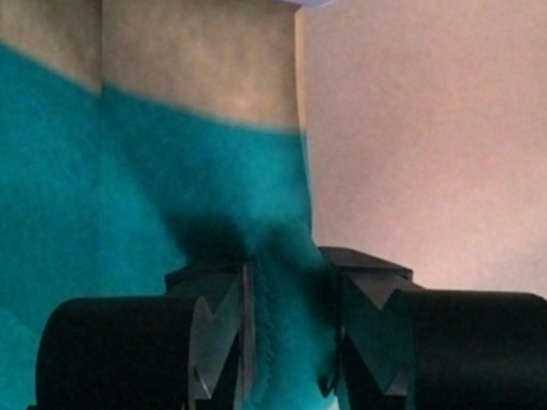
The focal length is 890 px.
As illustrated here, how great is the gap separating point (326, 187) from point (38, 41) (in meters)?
1.699

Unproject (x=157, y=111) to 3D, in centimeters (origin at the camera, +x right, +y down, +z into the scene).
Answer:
(-2.3, -1.8, 17.2)

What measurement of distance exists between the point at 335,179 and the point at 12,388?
64.61 inches

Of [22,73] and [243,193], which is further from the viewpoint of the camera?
[22,73]

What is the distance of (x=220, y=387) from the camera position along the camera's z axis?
155 millimetres

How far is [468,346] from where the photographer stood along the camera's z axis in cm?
10.7

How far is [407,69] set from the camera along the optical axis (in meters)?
1.921

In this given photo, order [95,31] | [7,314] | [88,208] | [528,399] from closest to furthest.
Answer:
[528,399], [95,31], [88,208], [7,314]

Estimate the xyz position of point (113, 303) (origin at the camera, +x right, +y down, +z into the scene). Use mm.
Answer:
(-21, 13, 113)

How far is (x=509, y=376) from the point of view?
10.6cm

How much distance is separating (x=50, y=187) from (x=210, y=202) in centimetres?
5.2

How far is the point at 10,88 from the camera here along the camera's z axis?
19.8 cm

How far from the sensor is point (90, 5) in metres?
0.174

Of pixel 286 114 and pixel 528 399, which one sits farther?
pixel 286 114

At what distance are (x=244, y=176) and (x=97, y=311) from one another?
6.0 centimetres

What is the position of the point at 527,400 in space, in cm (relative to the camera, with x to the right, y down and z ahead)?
(3.0, 2.3, 10.7)

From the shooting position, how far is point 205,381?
120 mm

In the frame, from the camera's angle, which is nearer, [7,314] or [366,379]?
[366,379]

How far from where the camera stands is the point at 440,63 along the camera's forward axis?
1996 mm

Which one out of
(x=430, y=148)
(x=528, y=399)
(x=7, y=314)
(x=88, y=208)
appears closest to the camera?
(x=528, y=399)

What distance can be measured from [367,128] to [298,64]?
1755 mm

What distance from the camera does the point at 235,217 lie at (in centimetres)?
16.6

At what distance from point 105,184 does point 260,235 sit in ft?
0.139
